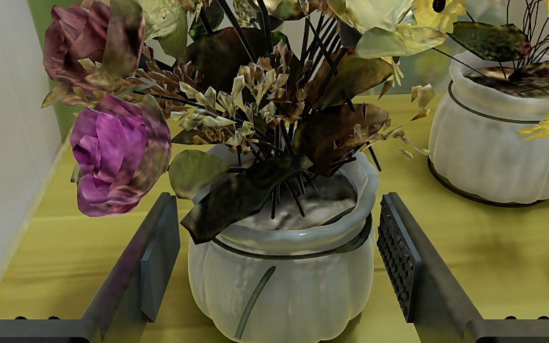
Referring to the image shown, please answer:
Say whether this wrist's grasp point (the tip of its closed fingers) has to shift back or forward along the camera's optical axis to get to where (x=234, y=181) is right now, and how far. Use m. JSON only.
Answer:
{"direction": "back", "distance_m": 0.025}

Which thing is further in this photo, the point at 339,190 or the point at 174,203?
the point at 339,190

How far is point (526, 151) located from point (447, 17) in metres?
0.092

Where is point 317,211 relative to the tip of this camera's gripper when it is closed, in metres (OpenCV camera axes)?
(0.016, -0.003, 0.003)

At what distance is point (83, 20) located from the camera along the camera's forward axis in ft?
0.531

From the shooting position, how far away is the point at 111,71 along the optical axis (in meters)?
0.156

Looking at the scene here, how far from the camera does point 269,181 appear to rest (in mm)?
172

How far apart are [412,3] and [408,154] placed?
5.2 centimetres

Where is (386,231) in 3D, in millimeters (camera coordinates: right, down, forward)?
(43, 23, 185)

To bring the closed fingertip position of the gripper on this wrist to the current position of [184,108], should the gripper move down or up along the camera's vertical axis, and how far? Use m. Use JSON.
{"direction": "up", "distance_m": 0.042}

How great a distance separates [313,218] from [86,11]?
0.375 ft

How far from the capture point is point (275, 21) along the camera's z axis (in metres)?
0.199

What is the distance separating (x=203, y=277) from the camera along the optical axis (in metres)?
0.217

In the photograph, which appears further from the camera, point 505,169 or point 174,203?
point 505,169

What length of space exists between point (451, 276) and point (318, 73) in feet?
0.314

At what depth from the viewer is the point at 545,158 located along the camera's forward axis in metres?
0.288

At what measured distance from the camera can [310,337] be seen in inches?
8.33

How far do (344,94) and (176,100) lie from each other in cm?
6.2

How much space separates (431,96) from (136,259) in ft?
0.368

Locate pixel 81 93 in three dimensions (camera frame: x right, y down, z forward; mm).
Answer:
(-62, -25, 157)

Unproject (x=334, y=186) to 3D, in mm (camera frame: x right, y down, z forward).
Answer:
(27, 7, 219)

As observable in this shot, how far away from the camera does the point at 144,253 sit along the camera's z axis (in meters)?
0.156

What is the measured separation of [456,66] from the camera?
12.29 inches

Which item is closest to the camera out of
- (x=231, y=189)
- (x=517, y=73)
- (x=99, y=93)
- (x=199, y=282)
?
(x=99, y=93)

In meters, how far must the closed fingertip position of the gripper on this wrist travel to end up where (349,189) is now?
0.039

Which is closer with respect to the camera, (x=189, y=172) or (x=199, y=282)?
(x=189, y=172)

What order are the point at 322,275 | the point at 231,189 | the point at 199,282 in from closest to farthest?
the point at 231,189 → the point at 322,275 → the point at 199,282
